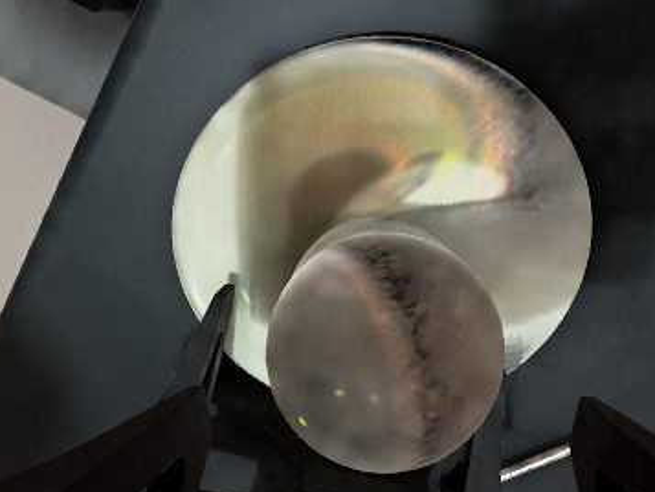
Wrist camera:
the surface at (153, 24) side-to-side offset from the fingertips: Left by 7.3 centimeters.
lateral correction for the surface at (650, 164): Right.
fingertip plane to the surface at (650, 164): 9.3 centimeters.
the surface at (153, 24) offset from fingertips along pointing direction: 9.2 centimeters.
